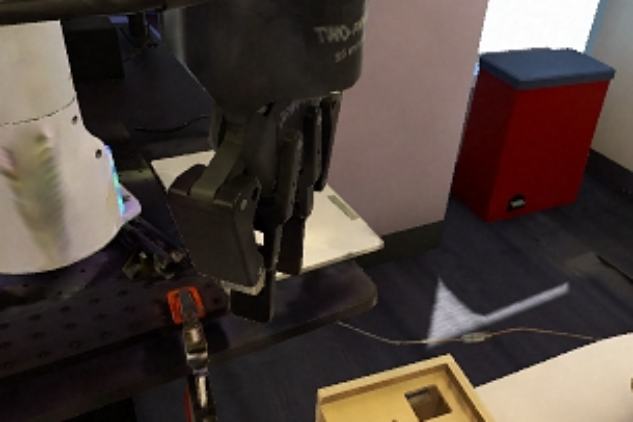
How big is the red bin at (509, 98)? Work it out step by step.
True span ≈ 69.7 cm
Opposite edges: (514, 215), (550, 50)
Span in pixels = sqrt((550 - 514)^2 + (215 - 50)^2) = 169 px
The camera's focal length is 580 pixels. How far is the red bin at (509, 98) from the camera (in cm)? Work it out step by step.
Depth = focal length * true span / span in pixels = 580 * 69.7 / 169 = 239.2 cm
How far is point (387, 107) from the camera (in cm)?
175.3
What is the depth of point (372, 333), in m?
1.834
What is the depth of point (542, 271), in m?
2.207
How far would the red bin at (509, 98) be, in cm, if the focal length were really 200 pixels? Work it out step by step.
Depth = focal length * true span / span in pixels = 200 * 69.7 / 169 = 82.5 cm
